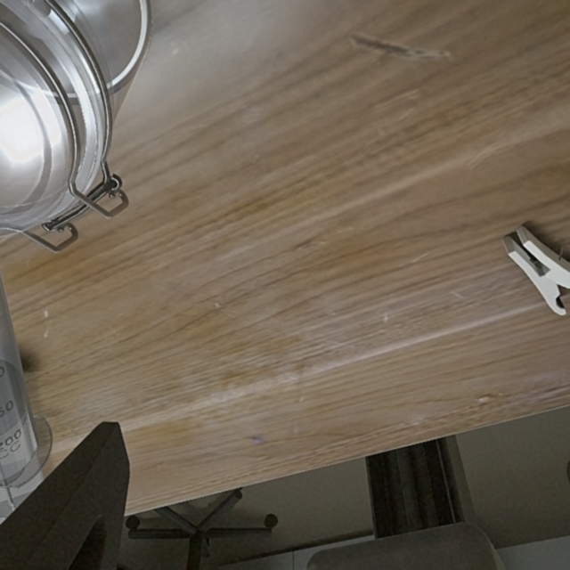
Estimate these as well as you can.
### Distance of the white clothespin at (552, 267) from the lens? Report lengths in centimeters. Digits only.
27.5

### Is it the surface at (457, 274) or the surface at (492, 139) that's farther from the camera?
surface at (457, 274)

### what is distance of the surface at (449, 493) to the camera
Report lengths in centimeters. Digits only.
62.5

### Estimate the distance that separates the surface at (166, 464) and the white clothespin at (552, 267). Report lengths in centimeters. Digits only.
30.1

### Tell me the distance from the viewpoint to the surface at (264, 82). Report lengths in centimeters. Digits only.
22.2

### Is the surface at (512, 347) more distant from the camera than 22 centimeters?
Yes.

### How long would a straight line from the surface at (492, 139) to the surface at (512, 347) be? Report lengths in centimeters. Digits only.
14.4

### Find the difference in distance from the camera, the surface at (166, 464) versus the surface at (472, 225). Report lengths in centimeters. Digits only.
15.5

